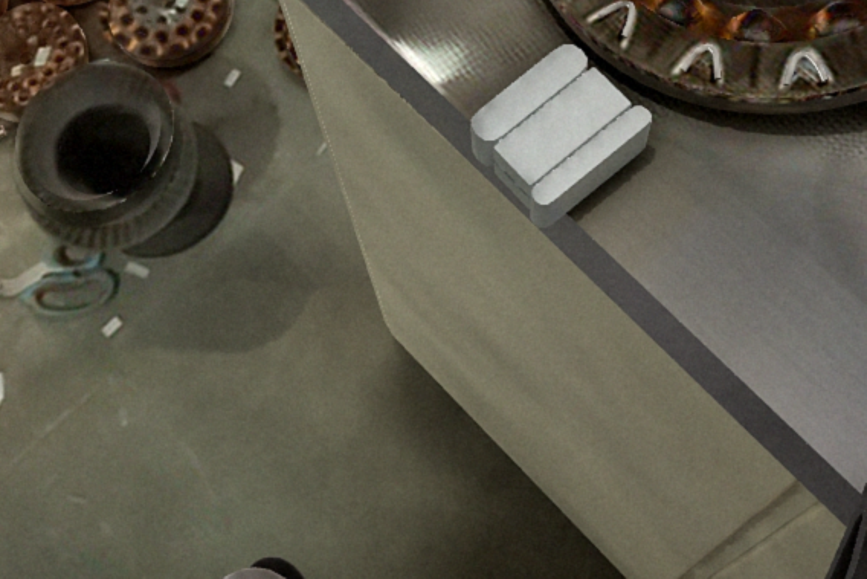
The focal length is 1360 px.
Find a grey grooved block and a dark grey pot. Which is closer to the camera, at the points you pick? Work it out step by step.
Grey grooved block: at (559, 139), depth ≈ 40.4 cm
Dark grey pot: at (61, 144), depth ≈ 136.5 cm
Comparison: 40.4 < 136.5
Answer: grey grooved block
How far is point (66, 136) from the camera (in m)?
1.367
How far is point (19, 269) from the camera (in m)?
1.342
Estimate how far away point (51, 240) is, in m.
1.346
